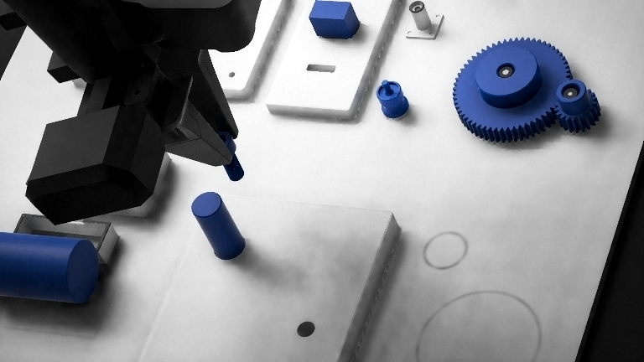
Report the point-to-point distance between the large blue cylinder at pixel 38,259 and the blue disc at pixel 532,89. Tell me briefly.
Estimated: 0.9 ft.

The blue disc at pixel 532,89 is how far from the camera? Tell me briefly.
It's roughly 4.1 ft from the lens.

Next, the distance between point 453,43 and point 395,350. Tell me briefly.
Best guess: 0.6 ft.

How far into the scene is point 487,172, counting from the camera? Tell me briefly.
4.1 ft from the camera.

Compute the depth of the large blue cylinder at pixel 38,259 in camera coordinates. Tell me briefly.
That's 4.2 ft.

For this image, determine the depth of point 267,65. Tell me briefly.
About 4.4 ft from the camera.

